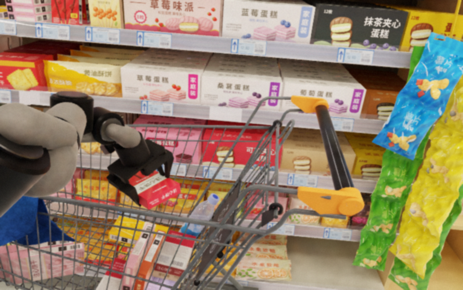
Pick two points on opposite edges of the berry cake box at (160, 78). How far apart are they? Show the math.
Actual size ~ 9.1 cm
Edge pixels: (159, 96), (162, 65)
Apparent size = sqrt((162 - 159)**2 + (96 - 65)**2) = 31 px
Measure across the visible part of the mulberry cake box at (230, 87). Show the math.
Actual size ~ 22.8 cm
Edge pixels: (201, 85), (281, 91)
Apparent size = sqrt((281 - 201)**2 + (91 - 85)**2) = 80 px
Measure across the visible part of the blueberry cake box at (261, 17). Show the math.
Actual size ~ 23.2 cm
Edge pixels: (223, 14), (312, 22)
Apparent size = sqrt((312 - 223)**2 + (22 - 14)**2) = 89 px
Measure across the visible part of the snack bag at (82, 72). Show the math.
Actual size ~ 8.0 cm
Edge pixels: (81, 89), (83, 62)
Apparent size = sqrt((83 - 81)**2 + (89 - 62)**2) = 27 px
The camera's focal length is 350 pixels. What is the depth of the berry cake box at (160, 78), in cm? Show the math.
Depth = focal length * actual size / apparent size = 350 * 9.1 / 31 = 102.7 cm
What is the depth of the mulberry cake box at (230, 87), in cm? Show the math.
Depth = focal length * actual size / apparent size = 350 * 22.8 / 80 = 99.8 cm
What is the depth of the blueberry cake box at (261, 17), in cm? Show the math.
Depth = focal length * actual size / apparent size = 350 * 23.2 / 89 = 91.2 cm
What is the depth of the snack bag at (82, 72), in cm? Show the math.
Depth = focal length * actual size / apparent size = 350 * 8.0 / 27 = 103.7 cm
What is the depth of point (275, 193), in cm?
60.0
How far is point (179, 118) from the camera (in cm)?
119.9
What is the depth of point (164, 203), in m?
1.19
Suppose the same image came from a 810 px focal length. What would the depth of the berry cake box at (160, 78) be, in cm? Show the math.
Depth = focal length * actual size / apparent size = 810 * 9.1 / 31 = 237.8 cm
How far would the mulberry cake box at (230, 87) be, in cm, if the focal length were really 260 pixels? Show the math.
Depth = focal length * actual size / apparent size = 260 * 22.8 / 80 = 74.1 cm
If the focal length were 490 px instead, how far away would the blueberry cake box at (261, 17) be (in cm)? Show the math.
Depth = focal length * actual size / apparent size = 490 * 23.2 / 89 = 127.7 cm
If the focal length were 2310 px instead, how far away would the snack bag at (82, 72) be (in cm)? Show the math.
Depth = focal length * actual size / apparent size = 2310 * 8.0 / 27 = 684.4 cm
